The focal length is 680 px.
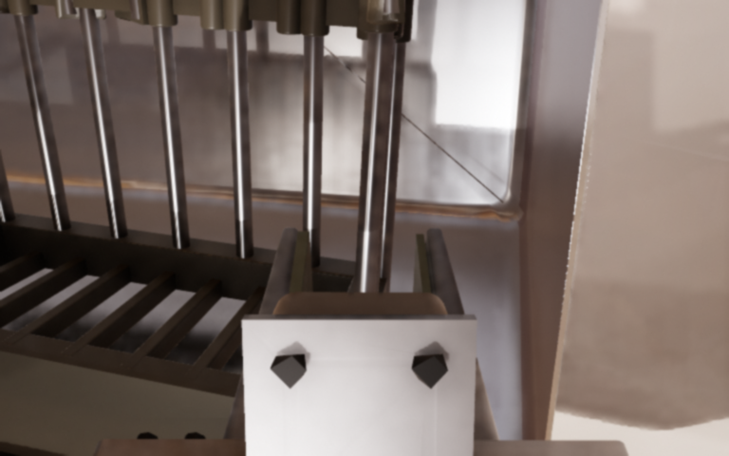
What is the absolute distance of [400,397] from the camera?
79 millimetres

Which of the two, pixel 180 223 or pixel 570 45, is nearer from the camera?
pixel 570 45

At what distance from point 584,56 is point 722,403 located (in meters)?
0.083

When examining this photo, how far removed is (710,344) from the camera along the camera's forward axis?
14.3 cm

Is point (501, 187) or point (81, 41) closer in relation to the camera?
point (501, 187)

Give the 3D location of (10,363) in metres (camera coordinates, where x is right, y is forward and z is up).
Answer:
(-0.119, 0.226, -0.045)

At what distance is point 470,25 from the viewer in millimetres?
347

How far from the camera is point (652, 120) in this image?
0.128 metres

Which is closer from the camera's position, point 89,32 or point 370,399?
point 370,399

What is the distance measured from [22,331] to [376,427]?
7.87 inches

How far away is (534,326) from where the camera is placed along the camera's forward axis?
247 mm

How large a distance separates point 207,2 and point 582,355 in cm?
17.2

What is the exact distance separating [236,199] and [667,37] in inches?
7.13

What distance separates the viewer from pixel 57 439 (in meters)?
0.235

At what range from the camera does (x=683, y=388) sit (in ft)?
0.487

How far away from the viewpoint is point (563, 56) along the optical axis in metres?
0.209

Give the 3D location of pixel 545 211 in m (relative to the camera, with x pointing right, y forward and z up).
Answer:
(0.063, 0.237, 0.006)

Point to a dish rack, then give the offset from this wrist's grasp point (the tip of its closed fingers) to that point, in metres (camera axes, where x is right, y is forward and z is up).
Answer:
[83,380], offset (-0.091, 0.039, -0.040)
